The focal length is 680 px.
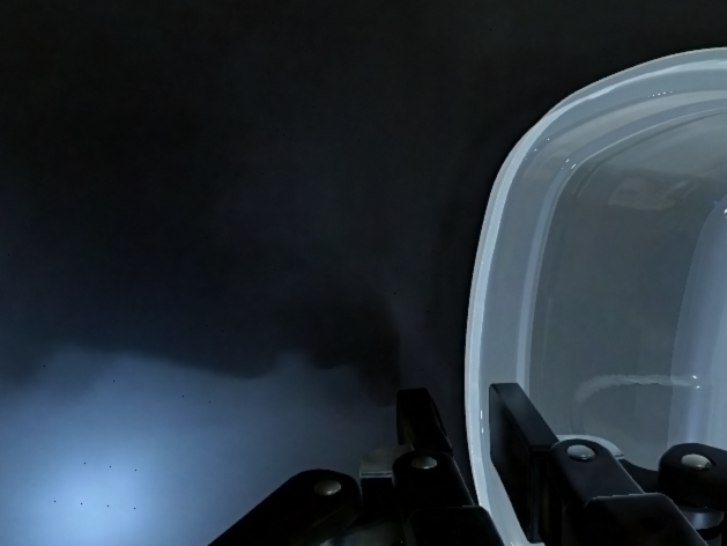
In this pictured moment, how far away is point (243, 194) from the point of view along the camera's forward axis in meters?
0.160

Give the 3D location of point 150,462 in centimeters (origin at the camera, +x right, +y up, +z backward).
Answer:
(-5.1, -4.6, -16.2)

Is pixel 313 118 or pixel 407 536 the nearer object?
pixel 407 536

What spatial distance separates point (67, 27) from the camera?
0.140 m

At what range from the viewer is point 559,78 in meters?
0.190

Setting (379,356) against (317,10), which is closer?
(317,10)

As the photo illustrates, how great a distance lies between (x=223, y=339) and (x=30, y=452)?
49 mm

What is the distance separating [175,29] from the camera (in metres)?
0.148

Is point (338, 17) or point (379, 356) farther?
point (379, 356)

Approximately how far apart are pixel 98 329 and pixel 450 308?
0.092 metres

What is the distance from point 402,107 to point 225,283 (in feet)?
0.206

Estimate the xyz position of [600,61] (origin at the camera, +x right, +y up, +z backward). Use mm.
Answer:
(67, 60, -195)

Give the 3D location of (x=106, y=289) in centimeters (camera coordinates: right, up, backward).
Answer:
(-5.8, -0.4, -15.1)

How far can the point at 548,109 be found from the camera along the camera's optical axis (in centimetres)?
19.0

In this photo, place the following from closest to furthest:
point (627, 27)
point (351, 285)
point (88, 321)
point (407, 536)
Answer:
point (407, 536) < point (88, 321) < point (351, 285) < point (627, 27)

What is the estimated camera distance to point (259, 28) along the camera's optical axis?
0.509 ft

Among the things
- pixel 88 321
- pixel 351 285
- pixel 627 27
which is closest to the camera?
pixel 88 321

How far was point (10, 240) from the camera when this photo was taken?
0.142 metres

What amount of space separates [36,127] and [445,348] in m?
0.116

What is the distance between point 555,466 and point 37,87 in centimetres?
12.6

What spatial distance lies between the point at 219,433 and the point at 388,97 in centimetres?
9.4

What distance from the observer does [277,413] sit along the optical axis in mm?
173

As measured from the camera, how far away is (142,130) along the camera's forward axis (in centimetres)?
14.9
